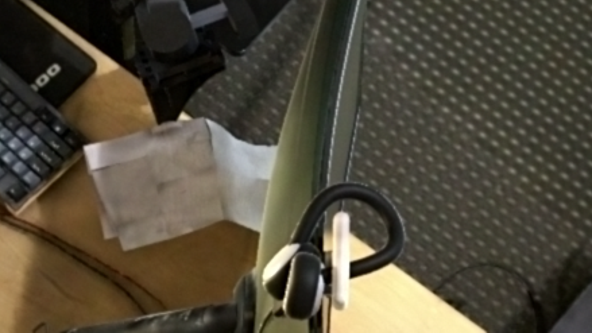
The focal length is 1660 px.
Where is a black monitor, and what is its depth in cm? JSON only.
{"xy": [317, 233], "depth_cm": 159.0}
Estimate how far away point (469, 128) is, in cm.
304.5
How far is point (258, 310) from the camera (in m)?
1.632
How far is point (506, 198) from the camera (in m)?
2.992
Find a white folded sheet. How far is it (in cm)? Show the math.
Location: (174, 181)
Opposite edges: (176, 121), (192, 231)
Size in the image = sqrt((192 - 176)^2 + (231 - 121)^2) = 111 px
Actual size: about 13.5 cm
Distance = focal length * actual size / size in the image = 1660 * 13.5 / 111 = 201.9 cm
